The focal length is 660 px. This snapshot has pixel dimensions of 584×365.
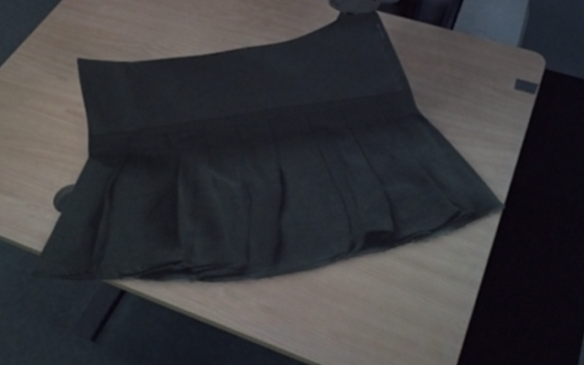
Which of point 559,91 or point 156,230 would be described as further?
point 559,91

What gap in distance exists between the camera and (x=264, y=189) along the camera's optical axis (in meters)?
0.90

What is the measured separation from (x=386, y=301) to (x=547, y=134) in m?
1.09

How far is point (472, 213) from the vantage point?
2.859 feet

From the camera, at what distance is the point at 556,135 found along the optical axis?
5.614 feet

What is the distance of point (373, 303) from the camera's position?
2.658ft

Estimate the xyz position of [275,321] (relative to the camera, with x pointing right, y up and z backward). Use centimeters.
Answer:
(-2.0, -16.8, -80.1)

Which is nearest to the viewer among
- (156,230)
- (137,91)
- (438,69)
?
(137,91)

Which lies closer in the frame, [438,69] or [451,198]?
[451,198]

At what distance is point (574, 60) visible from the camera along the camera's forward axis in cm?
187.0

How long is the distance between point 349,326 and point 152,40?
1.903 ft

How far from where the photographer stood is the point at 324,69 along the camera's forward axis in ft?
2.71

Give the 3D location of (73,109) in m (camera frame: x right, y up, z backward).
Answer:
(-0.330, 0.111, -1.007)

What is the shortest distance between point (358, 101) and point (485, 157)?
20.8 centimetres

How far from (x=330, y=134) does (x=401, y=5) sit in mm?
726

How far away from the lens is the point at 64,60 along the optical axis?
3.499ft

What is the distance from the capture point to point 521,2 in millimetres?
1524
